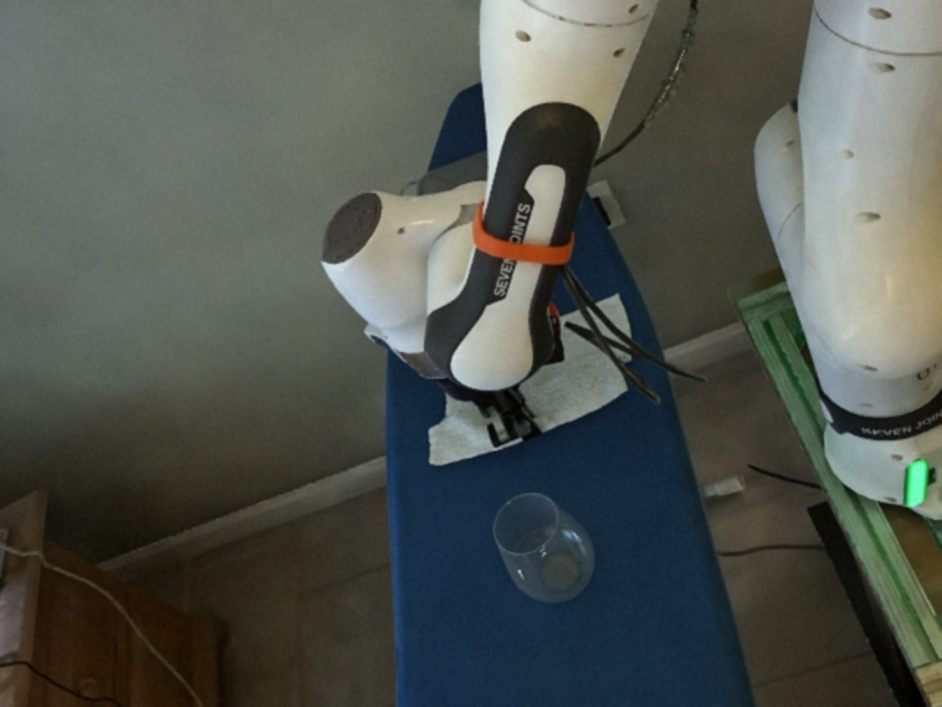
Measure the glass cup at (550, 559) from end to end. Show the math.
Physical span ≈ 11.5 cm
Opposite edges: (518, 495), (570, 599)
Span in pixels = sqrt((570 - 518)^2 + (599 - 495)^2) = 116 px
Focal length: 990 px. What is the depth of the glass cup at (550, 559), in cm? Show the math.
Depth = focal length * physical span / span in pixels = 990 * 11.5 / 116 = 98.1 cm
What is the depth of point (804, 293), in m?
0.716
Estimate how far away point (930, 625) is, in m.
0.904
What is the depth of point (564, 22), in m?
0.586
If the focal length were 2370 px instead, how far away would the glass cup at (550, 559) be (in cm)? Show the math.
Depth = focal length * physical span / span in pixels = 2370 * 11.5 / 116 = 235.0 cm
